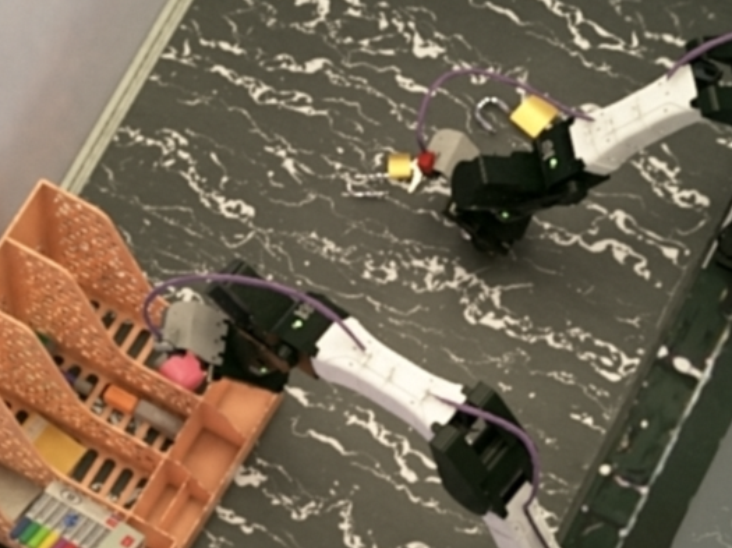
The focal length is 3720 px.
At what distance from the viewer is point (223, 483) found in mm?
4345

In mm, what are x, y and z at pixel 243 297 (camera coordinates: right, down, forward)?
(-134, 26, 4077)

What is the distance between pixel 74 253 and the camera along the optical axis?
4379mm

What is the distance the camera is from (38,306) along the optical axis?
14.262 ft

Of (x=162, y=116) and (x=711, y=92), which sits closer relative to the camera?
(x=711, y=92)

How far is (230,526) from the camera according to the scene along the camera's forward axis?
4.36 m

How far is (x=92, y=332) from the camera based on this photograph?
4.32 metres

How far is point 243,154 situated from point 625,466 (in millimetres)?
607

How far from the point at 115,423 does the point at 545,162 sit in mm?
607

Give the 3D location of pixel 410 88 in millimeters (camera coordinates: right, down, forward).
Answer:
(55, -228, 4581)

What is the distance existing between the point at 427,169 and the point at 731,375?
0.45 meters

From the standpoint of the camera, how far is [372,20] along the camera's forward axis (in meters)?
4.62

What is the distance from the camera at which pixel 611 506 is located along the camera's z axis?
4.38 metres

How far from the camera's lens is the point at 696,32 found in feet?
15.15

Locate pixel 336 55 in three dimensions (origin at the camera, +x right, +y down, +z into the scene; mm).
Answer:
(-36, -270, 4596)

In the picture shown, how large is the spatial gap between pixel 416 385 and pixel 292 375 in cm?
48.4

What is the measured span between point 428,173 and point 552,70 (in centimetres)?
30.5

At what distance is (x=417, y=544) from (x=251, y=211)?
1.534 ft

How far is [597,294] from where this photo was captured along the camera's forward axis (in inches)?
176.51

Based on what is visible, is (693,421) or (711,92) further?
(693,421)

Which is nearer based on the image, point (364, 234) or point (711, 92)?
point (711, 92)
